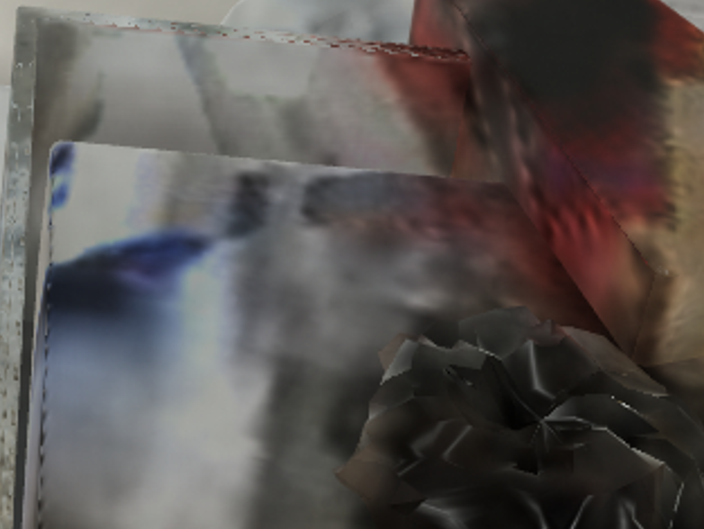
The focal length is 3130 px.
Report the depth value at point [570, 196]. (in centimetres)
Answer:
55.0 cm.
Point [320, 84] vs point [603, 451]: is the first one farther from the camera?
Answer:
Yes.
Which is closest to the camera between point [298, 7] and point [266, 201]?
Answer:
Point [266, 201].
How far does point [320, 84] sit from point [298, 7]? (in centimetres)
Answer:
9.5 cm.
